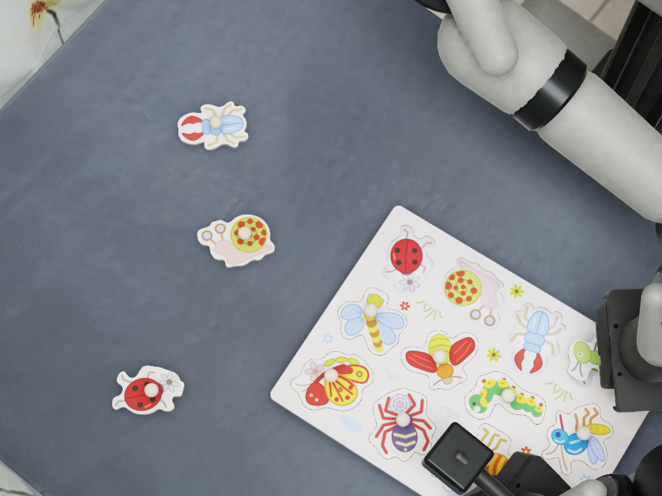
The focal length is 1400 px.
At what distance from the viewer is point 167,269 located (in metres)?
1.302

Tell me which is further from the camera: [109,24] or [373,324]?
[109,24]

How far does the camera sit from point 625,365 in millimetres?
1155

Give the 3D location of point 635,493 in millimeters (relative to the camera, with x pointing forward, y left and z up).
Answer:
(1033, -225, -182)

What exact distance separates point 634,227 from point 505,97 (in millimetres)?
360

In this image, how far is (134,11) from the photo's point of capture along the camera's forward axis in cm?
138.6

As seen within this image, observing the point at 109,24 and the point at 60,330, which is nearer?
the point at 60,330

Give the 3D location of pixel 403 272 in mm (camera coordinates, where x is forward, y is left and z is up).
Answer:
(1300, -68, -22)

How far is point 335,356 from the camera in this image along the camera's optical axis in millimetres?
1270

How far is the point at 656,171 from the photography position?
40.07 inches

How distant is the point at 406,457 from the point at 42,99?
0.492m

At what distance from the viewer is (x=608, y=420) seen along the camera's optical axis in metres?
1.254

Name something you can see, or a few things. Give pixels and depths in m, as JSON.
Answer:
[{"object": "insect knob puzzle board", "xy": [504, 320], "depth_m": 1.282}]

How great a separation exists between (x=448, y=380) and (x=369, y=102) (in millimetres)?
286

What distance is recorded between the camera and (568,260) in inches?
51.51

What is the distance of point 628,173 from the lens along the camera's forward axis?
1.019 meters

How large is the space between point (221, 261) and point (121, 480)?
22.0cm

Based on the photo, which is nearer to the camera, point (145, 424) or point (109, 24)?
point (145, 424)
